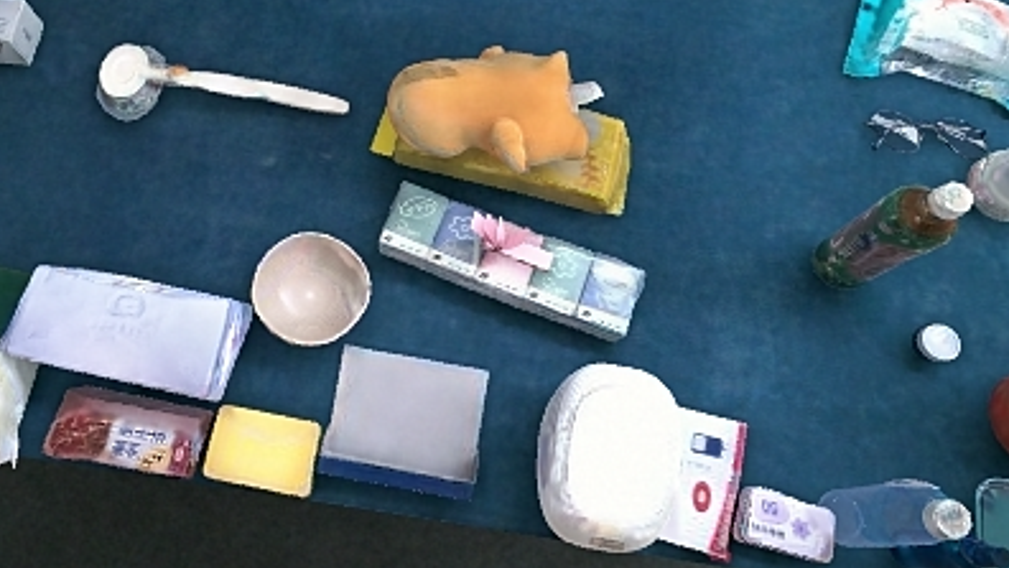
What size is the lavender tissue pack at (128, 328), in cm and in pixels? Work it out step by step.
Physical span ~ 22.1 cm
Opposite edges: (20, 305), (237, 353)
Span in the image = sqrt((237 - 20)**2 + (353 - 305)**2) = 222 px
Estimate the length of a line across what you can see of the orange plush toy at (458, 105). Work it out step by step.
Physical span ~ 19.7 cm
Opposite edges: (387, 100), (577, 116)
Span in the image = sqrt((577 - 387)**2 + (116 - 100)**2) = 191 px
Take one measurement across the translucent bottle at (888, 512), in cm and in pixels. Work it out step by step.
Physical span ~ 6.0 cm
Opposite edges: (887, 481), (891, 547)
Span in the image = sqrt((891 - 887)**2 + (547 - 481)**2) = 66 px
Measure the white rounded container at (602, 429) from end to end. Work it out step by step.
Physical span ~ 16.4 cm
Opposite edges: (608, 364), (608, 552)
Span in the image = 552 - 364 = 188 px
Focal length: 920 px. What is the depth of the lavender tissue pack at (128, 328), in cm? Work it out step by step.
Depth = focal length * physical span / span in the image = 920 * 22.1 / 222 = 91.6 cm
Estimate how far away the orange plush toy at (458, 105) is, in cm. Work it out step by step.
Depth = focal length * physical span / span in the image = 920 * 19.7 / 191 = 94.9 cm
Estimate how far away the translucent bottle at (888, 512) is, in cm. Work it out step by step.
Depth = focal length * physical span / span in the image = 920 * 6.0 / 66 = 83.6 cm
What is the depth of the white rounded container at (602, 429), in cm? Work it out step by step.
Depth = focal length * physical span / span in the image = 920 * 16.4 / 188 = 80.3 cm
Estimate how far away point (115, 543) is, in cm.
163.2
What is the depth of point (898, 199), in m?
0.847
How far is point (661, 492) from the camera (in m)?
0.821
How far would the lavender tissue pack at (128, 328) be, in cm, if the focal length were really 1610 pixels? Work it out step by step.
Depth = focal length * physical span / span in the image = 1610 * 22.1 / 222 = 160.3 cm
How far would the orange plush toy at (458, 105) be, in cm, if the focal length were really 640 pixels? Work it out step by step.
Depth = focal length * physical span / span in the image = 640 * 19.7 / 191 = 66.0 cm
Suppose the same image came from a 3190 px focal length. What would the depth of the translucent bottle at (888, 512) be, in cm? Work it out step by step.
Depth = focal length * physical span / span in the image = 3190 * 6.0 / 66 = 290.0 cm
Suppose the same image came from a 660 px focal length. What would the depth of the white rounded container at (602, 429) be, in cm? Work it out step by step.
Depth = focal length * physical span / span in the image = 660 * 16.4 / 188 = 57.6 cm
